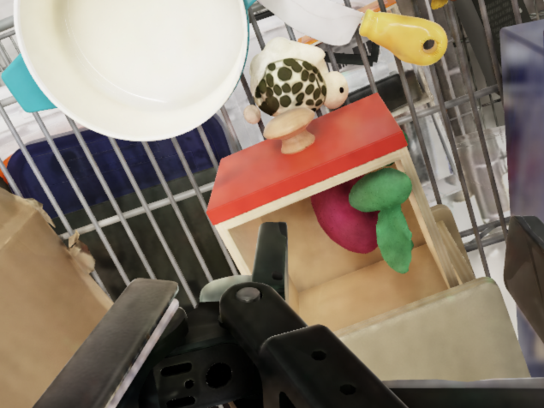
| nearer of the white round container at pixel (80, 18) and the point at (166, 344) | The point at (166, 344) |
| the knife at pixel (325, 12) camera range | 37cm |
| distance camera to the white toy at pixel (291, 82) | 37cm |
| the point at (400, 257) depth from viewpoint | 32cm |
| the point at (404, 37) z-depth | 37cm |
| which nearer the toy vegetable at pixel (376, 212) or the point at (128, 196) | The toy vegetable at pixel (376, 212) |
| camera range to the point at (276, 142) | 39cm |
